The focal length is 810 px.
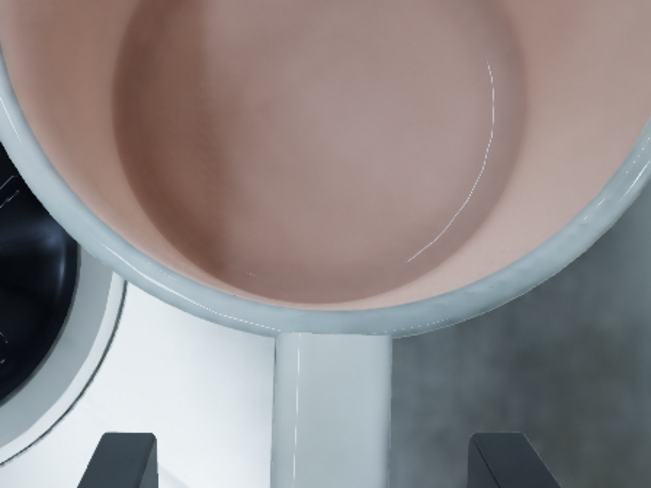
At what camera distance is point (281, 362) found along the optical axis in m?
0.10

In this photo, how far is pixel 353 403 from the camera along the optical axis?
0.338 feet

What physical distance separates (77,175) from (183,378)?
8.5 cm

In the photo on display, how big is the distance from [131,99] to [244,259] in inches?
1.83

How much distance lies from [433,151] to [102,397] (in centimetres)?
9.9

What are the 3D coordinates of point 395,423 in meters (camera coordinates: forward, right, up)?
(0.194, 0.017, -0.043)

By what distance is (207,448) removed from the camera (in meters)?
0.19

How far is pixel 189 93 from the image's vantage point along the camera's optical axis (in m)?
0.19

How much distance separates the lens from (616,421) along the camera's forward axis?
19.4cm

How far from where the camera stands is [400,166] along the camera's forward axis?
19.1 cm

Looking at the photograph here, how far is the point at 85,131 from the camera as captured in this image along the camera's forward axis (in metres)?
0.15

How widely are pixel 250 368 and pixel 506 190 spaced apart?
0.07 meters

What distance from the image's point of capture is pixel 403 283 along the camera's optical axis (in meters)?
0.18

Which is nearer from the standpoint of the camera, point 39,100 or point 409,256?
point 39,100

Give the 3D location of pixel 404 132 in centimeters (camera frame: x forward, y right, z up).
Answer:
(19.1, 1.9, 2.6)

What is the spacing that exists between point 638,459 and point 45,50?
15.8 cm

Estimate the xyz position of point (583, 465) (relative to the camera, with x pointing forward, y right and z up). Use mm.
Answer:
(194, 60, -52)

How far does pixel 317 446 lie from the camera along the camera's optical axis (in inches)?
4.03
